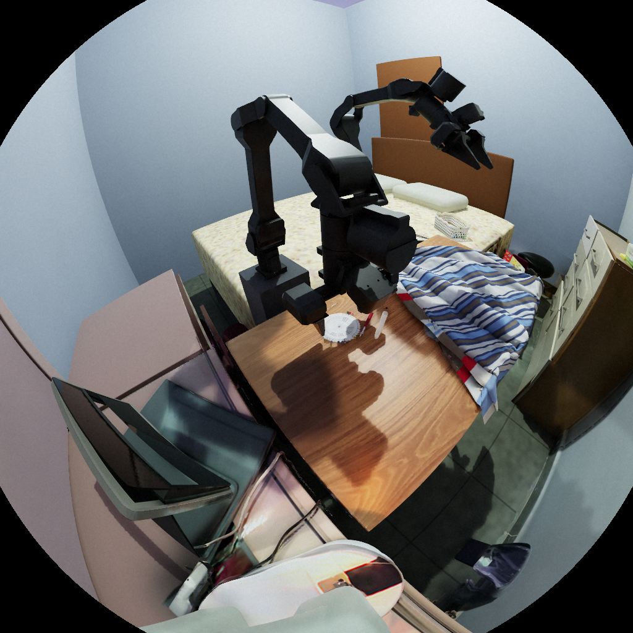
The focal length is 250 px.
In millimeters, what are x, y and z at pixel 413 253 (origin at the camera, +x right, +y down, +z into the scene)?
(112, -73, 266)

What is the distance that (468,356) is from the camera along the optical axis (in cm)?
35.0

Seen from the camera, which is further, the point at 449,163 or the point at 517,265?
the point at 449,163

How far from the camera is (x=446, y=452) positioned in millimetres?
255

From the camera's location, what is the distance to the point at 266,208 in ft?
1.58

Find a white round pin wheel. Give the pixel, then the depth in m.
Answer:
(342, 321), 0.459 m

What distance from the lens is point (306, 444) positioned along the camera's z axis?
0.29m

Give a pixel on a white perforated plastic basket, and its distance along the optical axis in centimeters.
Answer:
(442,221), 112.0 centimeters

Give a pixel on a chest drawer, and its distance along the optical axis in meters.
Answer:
[563, 340], 0.677 meters

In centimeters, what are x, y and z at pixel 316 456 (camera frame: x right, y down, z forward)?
(0.0, 17.6, 27.8)

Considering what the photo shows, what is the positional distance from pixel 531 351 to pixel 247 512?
1836 millimetres

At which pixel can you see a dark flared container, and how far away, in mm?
[475,546], 513 mm

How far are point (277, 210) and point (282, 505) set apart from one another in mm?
1725

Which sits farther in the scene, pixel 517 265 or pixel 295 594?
pixel 517 265

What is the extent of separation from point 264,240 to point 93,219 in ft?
4.95

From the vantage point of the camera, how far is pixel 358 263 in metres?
0.33

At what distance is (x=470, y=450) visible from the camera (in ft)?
2.89

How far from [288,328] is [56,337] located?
2.309ft

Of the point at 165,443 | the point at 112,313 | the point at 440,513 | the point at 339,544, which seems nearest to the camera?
the point at 339,544

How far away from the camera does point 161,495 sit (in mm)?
145

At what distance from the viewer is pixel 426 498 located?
0.77 metres
